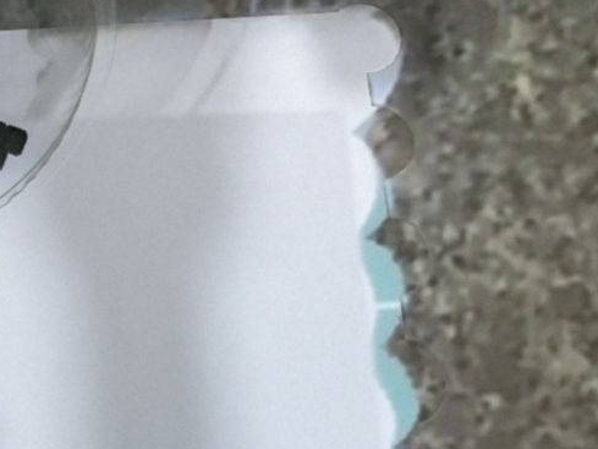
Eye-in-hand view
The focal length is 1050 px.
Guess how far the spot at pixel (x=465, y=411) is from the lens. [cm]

35cm.

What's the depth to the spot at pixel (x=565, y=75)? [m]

0.39m.

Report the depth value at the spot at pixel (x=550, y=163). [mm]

379mm.

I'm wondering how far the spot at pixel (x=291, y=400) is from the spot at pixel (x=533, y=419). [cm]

8cm.

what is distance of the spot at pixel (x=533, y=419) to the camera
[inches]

14in.

